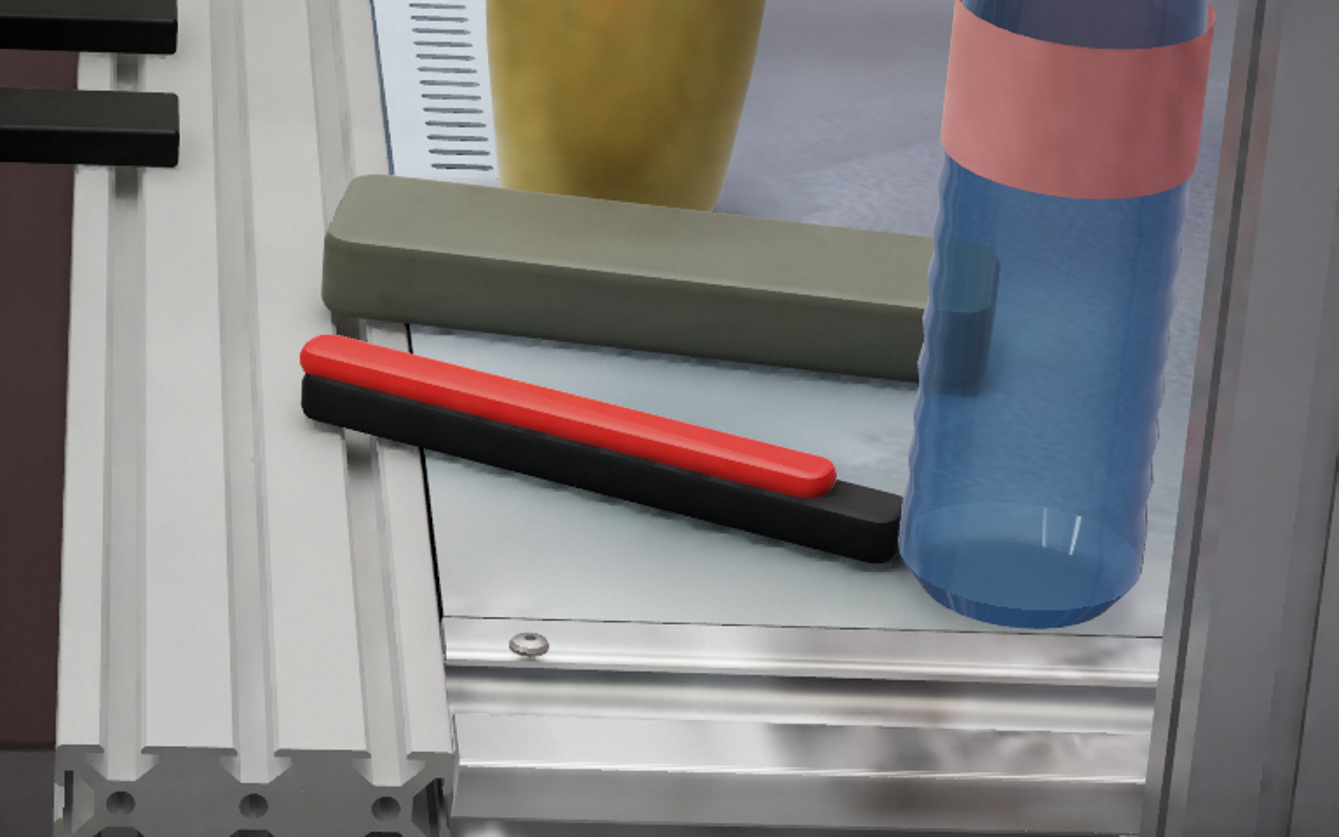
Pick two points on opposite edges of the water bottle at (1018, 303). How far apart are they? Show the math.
Actual size: about 5.8 cm
Opposite edges: (929, 294), (1171, 320)
Size in the image = sqrt((1171 - 929)^2 + (320 - 294)^2) = 243 px
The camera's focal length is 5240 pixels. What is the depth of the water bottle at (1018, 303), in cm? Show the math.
Depth = focal length * actual size / size in the image = 5240 * 5.8 / 243 = 125.1 cm
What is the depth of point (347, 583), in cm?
126.1
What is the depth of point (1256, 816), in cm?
114.7
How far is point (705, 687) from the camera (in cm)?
124.4
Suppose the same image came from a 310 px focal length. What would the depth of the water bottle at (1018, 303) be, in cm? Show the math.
Depth = focal length * actual size / size in the image = 310 * 5.8 / 243 = 7.4 cm
